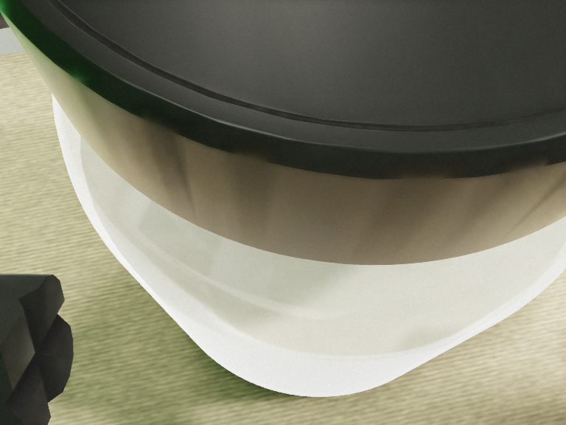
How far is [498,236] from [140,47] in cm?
4.5

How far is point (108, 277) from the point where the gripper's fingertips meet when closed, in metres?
0.15

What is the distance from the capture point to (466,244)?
0.07 metres

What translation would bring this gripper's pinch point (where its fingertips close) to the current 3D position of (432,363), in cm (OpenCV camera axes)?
(4.4, 3.9, 11.7)

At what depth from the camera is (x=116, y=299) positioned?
0.21m

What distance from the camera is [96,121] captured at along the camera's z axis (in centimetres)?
6.0

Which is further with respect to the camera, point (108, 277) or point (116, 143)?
point (108, 277)

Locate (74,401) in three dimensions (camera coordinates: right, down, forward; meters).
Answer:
(-0.072, 0.065, 0.196)

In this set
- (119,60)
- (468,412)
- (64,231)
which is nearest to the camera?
(119,60)

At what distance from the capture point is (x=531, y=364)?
0.655 ft

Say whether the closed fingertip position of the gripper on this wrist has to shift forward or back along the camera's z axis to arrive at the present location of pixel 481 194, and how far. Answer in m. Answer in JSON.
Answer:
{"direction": "back", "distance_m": 0.031}

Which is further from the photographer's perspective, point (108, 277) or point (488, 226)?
point (108, 277)

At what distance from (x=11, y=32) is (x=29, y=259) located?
109 millimetres

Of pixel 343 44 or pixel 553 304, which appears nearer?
pixel 343 44

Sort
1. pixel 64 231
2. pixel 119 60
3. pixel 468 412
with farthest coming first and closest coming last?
pixel 64 231
pixel 468 412
pixel 119 60

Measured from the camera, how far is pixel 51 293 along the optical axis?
7.6 cm

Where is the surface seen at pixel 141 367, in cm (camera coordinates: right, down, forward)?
(-5.0, 5.4, 20.0)

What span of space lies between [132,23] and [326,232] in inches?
1.12

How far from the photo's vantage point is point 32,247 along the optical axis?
21.7cm

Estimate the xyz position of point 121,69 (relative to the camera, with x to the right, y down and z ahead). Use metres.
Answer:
(-0.014, -0.013, 0.050)

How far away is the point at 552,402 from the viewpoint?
195 mm

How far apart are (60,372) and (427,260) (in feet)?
0.17

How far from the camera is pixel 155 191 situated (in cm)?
6.9

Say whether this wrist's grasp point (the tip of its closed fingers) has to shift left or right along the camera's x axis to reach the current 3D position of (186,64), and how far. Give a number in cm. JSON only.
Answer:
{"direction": "left", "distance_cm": 1.8}

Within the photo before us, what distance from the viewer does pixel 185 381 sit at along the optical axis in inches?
7.81

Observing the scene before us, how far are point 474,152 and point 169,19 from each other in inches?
1.18

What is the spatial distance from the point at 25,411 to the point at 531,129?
0.209ft
